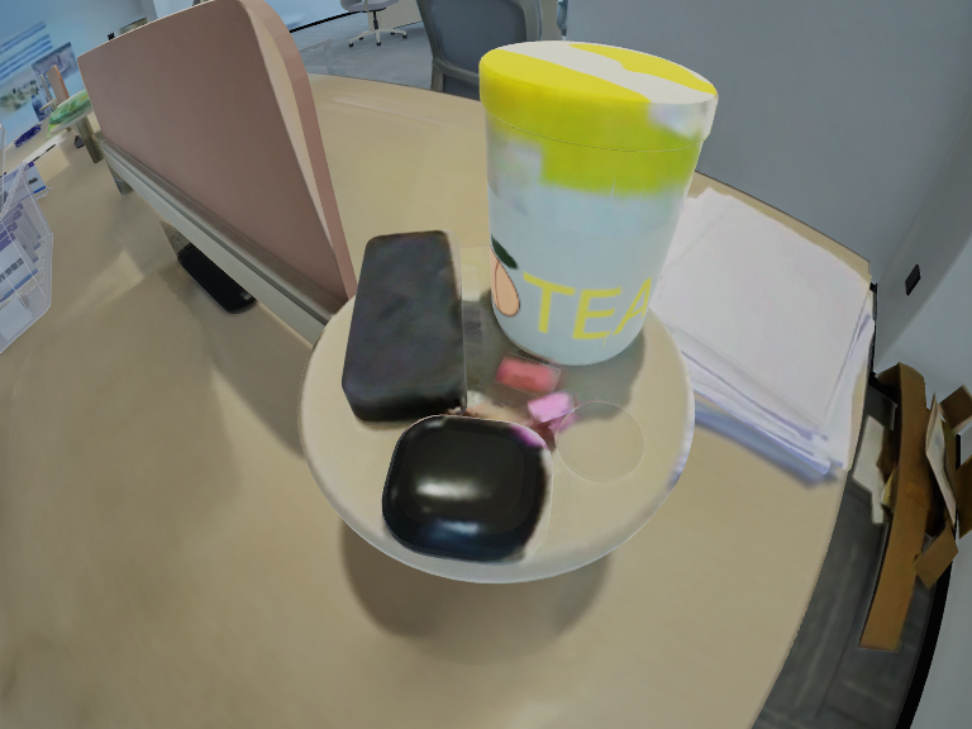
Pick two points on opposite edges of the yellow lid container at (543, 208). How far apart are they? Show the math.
True size ≈ 7.0 cm
Edges: (489, 231), (665, 258)
Size in the image = √((665 - 489)² + (258 - 231)²) = 178 px
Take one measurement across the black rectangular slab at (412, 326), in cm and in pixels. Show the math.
True size ≈ 4.9 cm
Edges: (349, 330), (463, 324)
Size in the image = √((463 - 349)² + (330 - 324)²) = 114 px
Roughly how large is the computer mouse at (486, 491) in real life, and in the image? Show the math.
True size ≈ 5.7 cm
Edges: (386, 477), (551, 501)
Size in the image = √((551 - 386)² + (501 - 477)²) = 167 px
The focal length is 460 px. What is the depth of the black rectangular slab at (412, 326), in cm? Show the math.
Depth = focal length × true size / size in the image = 460 × 4.9 / 114 = 19.8 cm
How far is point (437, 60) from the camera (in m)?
1.214
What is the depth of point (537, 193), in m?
0.143
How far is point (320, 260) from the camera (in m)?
0.242
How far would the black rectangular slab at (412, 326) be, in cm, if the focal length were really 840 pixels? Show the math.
Depth = focal length × true size / size in the image = 840 × 4.9 / 114 = 36.1 cm
